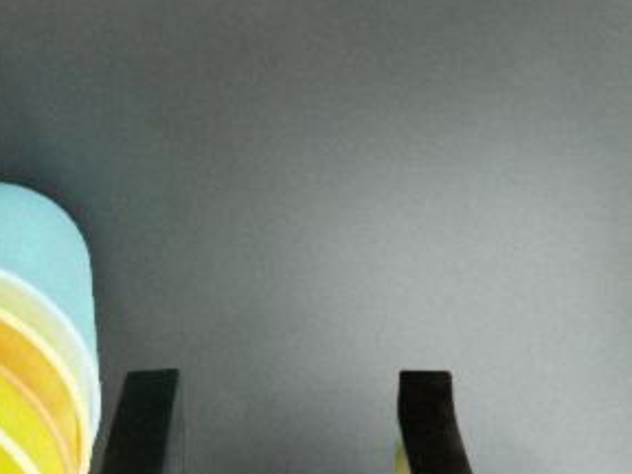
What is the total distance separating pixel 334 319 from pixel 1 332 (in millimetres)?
144

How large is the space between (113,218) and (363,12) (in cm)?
9.9

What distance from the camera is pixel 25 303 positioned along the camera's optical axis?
10.15 inches

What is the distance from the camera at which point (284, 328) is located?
364 mm

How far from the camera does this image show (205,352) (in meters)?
0.366

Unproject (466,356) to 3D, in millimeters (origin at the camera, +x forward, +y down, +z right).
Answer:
(373, 40, 50)

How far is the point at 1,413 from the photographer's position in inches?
8.48

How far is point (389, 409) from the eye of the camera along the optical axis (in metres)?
0.378

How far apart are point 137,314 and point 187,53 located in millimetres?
87

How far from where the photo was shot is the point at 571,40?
33.6 centimetres

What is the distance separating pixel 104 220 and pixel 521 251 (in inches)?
5.23

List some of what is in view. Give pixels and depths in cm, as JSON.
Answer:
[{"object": "yellow cup", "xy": [7, 295], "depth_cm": 25.5}]

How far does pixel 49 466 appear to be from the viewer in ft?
0.732

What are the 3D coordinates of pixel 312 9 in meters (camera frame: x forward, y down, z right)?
(0.327, -0.066, -0.001)

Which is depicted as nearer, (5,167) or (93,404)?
(93,404)

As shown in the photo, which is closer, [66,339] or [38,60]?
[66,339]

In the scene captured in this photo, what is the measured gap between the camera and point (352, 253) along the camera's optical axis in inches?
14.03
